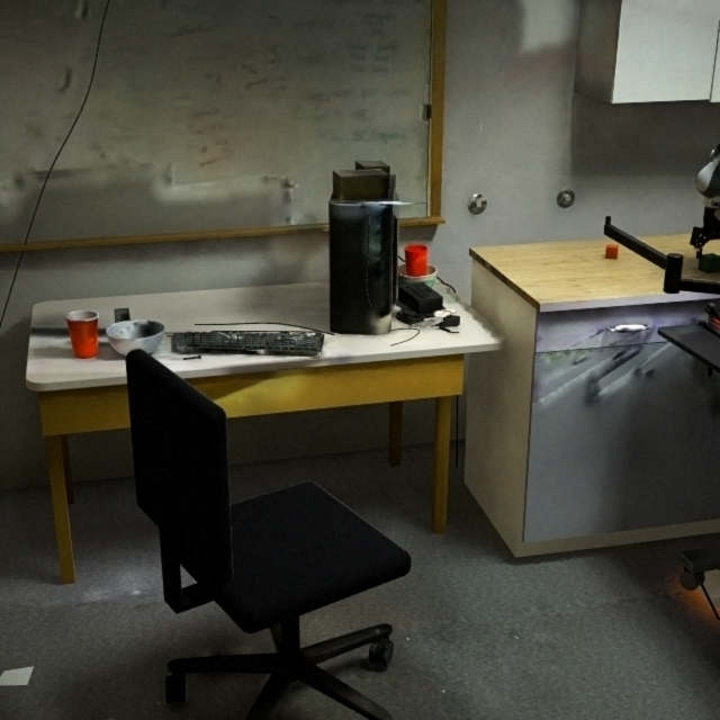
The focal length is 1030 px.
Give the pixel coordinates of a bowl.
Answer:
[120, 338]

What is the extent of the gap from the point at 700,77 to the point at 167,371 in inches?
91.46

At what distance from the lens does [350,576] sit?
7.889 feet

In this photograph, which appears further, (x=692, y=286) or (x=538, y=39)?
(x=538, y=39)

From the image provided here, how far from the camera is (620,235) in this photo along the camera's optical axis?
266.8 cm

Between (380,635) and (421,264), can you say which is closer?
(380,635)

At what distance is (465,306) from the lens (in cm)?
352.0

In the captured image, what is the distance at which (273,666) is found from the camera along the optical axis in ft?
8.78

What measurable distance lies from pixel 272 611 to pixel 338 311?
3.855 ft

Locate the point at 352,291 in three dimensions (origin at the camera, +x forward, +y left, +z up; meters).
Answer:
(3.184, 0.023, 0.211)

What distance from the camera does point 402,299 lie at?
138.51 inches

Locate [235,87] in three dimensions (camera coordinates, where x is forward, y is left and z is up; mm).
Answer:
(3486, 422, 925)

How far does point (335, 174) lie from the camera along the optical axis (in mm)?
3151

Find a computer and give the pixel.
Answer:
[352,224]

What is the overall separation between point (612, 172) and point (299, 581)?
2.31 metres

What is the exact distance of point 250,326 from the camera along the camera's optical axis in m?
3.31

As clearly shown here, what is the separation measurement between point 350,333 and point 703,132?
1773 millimetres

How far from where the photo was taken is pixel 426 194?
3797 mm

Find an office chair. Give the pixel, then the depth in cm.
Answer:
(179, 446), 220.6 cm

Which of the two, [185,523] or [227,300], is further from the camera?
[227,300]

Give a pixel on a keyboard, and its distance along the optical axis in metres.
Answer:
(304,347), 3.071 metres
